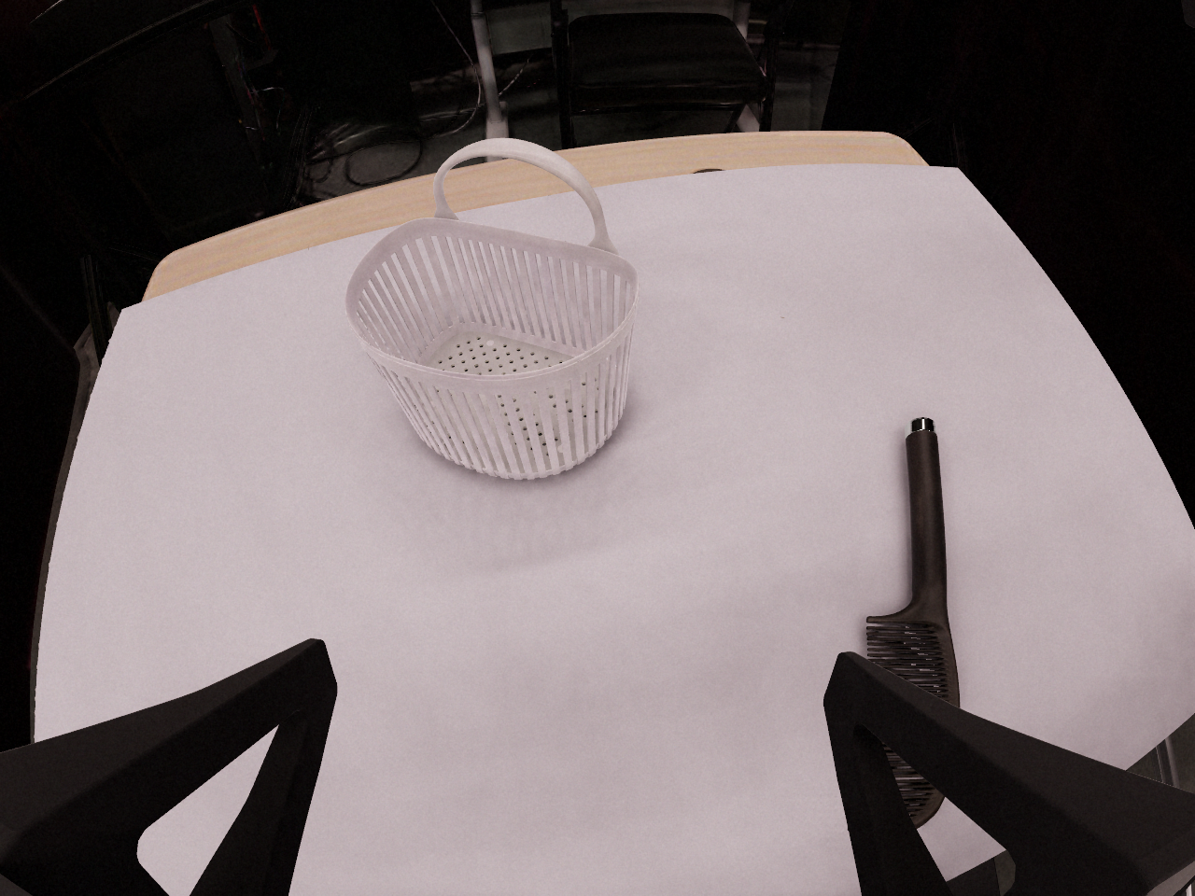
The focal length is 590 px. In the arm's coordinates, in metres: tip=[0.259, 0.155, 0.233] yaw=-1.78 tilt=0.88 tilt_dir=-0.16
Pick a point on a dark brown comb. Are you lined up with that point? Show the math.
Dark brown comb: at (925, 511)
Going straight down, the gripper lands at: (605, 722)
Error right in the picture ≈ 0.163 m
Error up in the picture ≈ 0.092 m
Picture right, in the arm's axes = (cos(yaw), sin(yaw)) = (cos(-1.78), sin(-1.78)) = (-0.208, -0.978)
Picture up, in the arm's axes = (-sin(yaw), cos(yaw)) = (0.978, -0.208)
Move = error right · picture right + error up · picture up = 0.163 · (-0.208, -0.978) + 0.092 · (0.978, -0.208) = (0.056, -0.179) m
Target = tip + move = (0.259, 0.155) + (0.056, -0.179) = (0.315, -0.024) m
Distance to move = √(0.056² + (-0.179)²) = 0.188 m
Lined up (within 0.02 m)? 0.188 ≥ 0.02, so no
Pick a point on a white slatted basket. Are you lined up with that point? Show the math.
White slatted basket: at (479, 405)
Going straight down, the gripper lands at: (605, 722)
Error right in the picture ≈ -0.050 m
Error up in the picture ≈ 0.121 m
Picture right, in the arm's axes = (cos(yaw), sin(yaw)) = (cos(-1.78), sin(-1.78)) = (-0.208, -0.978)
Picture up, in the arm's axes = (-sin(yaw), cos(yaw)) = (0.978, -0.208)
Move = error right · picture right + error up · picture up = -0.050 · (-0.208, -0.978) + 0.121 · (0.978, -0.208) = (0.129, 0.024) m
Target = tip + move = (0.259, 0.155) + (0.129, 0.024) = (0.388, 0.179) m
Distance to move = √(0.129² + 0.024²) = 0.131 m
Lined up (within 0.02 m)? 0.131 ≥ 0.02, so no
